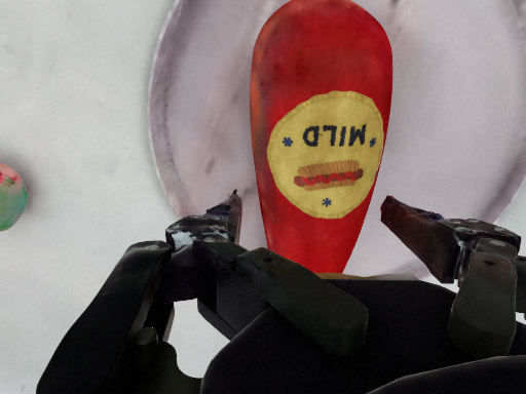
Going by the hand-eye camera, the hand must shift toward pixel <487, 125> up.
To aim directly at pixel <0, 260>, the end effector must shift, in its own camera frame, down.
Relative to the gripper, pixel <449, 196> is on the right.
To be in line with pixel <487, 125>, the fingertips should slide 13 cm right.
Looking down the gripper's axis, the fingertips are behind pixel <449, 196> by 3 cm.
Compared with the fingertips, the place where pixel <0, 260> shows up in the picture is lower.
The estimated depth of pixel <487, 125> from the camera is 21 cm.
